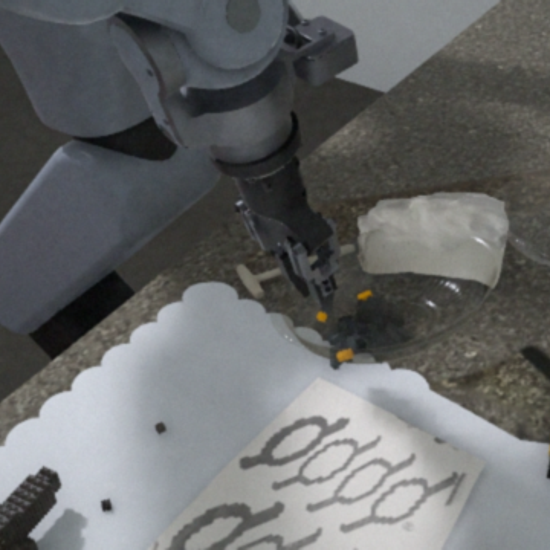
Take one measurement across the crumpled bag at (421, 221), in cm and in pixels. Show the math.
Real span ≈ 15.9 cm
Opposite edges: (357, 220), (508, 223)
Apparent span = sqrt((508 - 357)^2 + (223 - 220)^2) = 151 px
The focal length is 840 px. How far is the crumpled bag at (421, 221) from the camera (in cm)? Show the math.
Depth = focal length * real span / apparent span = 840 * 15.9 / 151 = 88.5 cm
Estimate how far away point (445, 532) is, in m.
0.67
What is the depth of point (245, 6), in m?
0.48
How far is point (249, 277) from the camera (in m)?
0.91
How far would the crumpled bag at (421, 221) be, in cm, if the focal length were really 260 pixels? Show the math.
Depth = focal length * real span / apparent span = 260 * 15.9 / 151 = 27.4 cm
